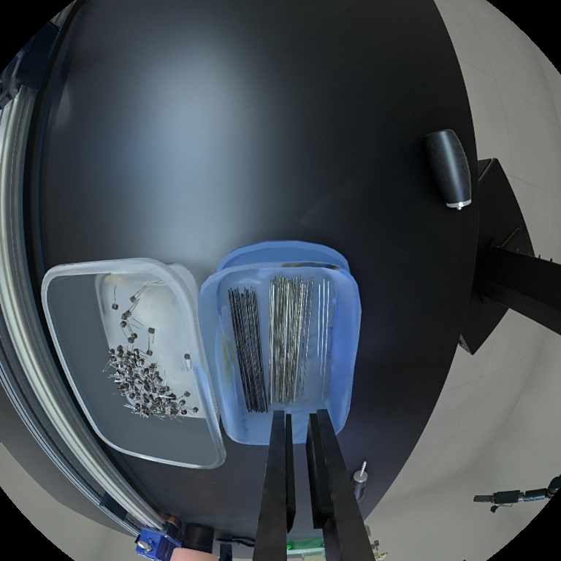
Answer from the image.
<question>Estimate depth: pixel column 313, row 309. Give it in mm.</question>
<answer>146 mm</answer>
<question>Estimate depth: the black barrel-shaped cylinder seen at column 447, row 170. Give it in mm.</question>
<answer>110 mm</answer>
<question>Estimate depth: pixel column 291, row 405. Give it in mm.</question>
<answer>166 mm</answer>
